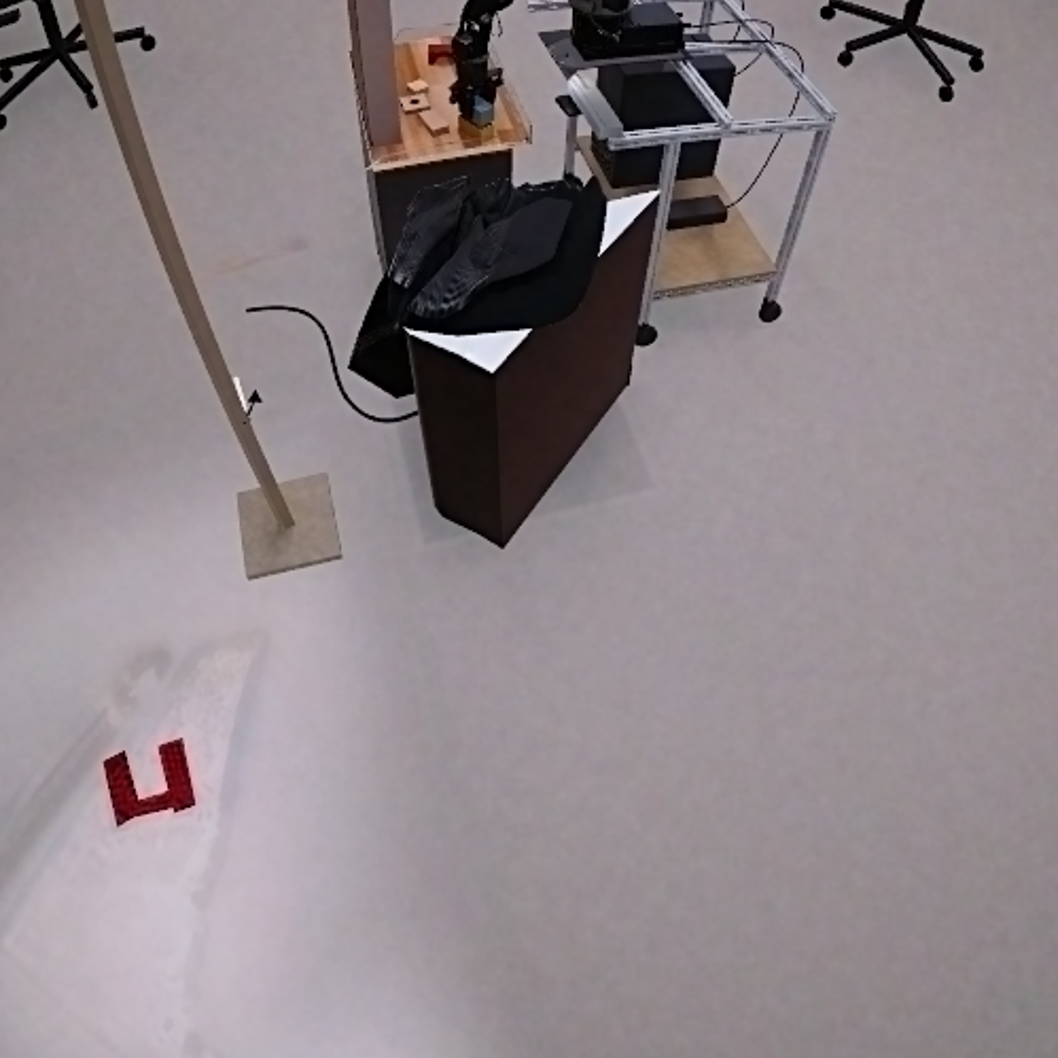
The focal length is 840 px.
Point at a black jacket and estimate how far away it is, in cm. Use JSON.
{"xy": [548, 234], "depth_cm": 112.5}
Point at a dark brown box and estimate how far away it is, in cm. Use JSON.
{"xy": [473, 431], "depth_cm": 121.3}
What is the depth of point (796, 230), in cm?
161.5
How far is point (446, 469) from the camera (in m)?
1.349
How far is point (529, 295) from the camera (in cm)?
110.9
